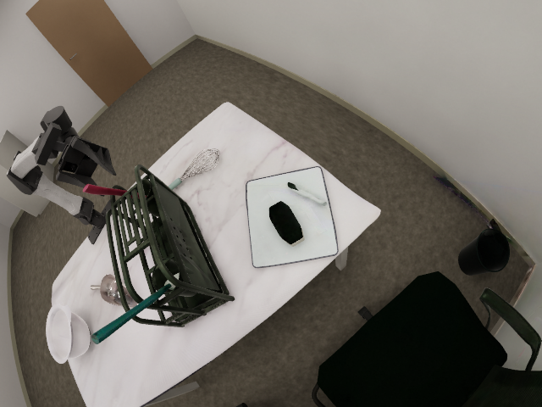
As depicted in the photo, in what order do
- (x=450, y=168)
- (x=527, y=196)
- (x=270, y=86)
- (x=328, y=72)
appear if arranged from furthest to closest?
1. (x=270, y=86)
2. (x=328, y=72)
3. (x=450, y=168)
4. (x=527, y=196)

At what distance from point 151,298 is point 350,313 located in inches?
39.82

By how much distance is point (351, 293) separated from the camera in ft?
3.718

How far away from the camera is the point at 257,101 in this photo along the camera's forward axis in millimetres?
1941

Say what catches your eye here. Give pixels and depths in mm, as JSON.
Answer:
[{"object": "dark green kitchen rack", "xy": [190, 242], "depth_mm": 576}, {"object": "whiteboard marker", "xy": [292, 188], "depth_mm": 646}, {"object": "whisk", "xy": [177, 181], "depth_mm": 770}, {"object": "utensil", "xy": [109, 191], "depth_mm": 441}, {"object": "white mixing bowl", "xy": [63, 345], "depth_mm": 568}, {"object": "whiteboard eraser", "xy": [284, 230], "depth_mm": 589}]

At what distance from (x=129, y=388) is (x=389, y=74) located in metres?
1.757

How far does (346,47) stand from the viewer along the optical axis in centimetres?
117.6

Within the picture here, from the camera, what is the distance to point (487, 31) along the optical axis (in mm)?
462

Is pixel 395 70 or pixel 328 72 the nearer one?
pixel 395 70

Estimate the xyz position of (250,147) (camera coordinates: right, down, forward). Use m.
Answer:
(-0.067, -0.183, 0.779)

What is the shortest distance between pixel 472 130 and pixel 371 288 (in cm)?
93.2

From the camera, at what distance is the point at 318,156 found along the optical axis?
5.045ft

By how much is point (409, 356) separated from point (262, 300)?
527 mm

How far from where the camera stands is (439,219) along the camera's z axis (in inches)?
45.21

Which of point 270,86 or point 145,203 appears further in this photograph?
point 270,86

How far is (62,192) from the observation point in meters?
0.636

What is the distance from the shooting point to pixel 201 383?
1099mm

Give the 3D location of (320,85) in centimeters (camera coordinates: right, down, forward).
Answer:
(38.4, -91.5, 171.8)
